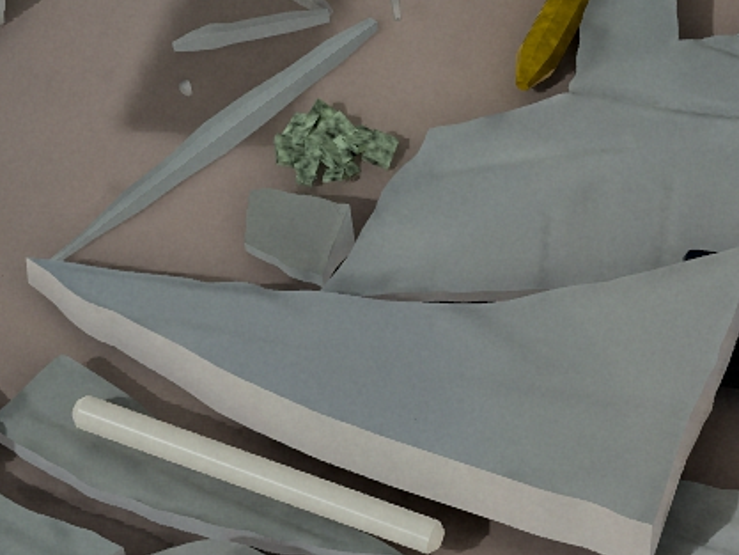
The off-white stick at x=289, y=488 appears at a camera distance of 85 centimetres.
In the real scene, the off-white stick at x=289, y=488 and the surface at x=543, y=192 are separated by 10 centimetres, point to point.
The camera's distance to the surface at x=236, y=479 comes out to 85 centimetres.
The estimated depth of the surface at x=608, y=31 from the camera is 94 centimetres.
